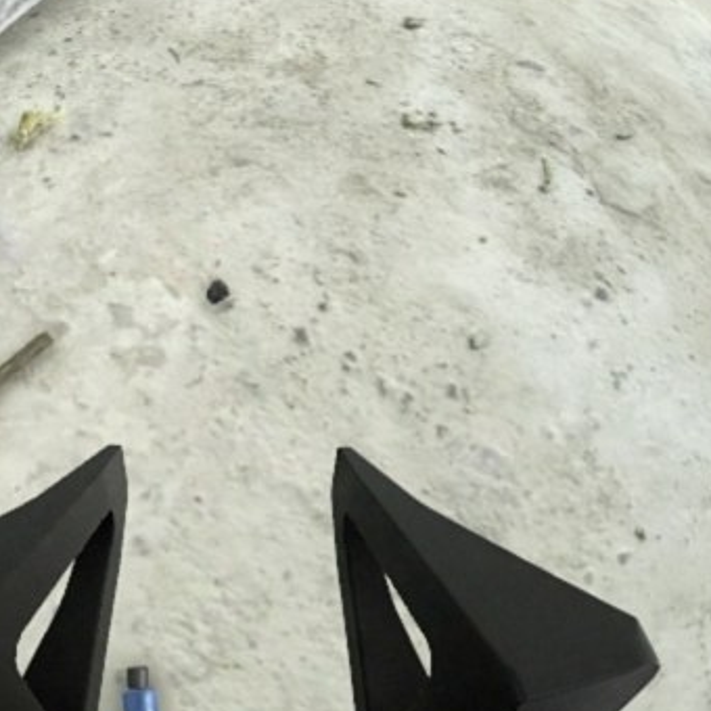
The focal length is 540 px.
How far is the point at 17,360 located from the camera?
32.4 centimetres

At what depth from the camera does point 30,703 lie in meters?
0.051

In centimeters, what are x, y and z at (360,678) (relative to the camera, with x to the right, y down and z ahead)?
(0.4, 5.9, 8.8)

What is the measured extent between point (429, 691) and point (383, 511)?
2.9cm

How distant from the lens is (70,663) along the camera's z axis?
0.076 m

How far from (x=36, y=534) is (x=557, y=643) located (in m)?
0.064

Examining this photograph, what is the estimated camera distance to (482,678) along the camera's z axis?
47 millimetres

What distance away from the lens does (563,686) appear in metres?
0.042

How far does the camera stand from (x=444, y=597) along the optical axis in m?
0.058

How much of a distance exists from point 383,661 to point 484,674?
4.9 cm

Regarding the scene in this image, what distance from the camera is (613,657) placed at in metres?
0.044

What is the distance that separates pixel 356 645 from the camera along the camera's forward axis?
92mm

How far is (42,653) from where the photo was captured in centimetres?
7.5

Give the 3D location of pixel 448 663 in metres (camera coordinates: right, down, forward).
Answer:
(0.012, 0.035, 0.055)

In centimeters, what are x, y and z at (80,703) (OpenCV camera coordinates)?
(-4.4, 6.3, 7.2)
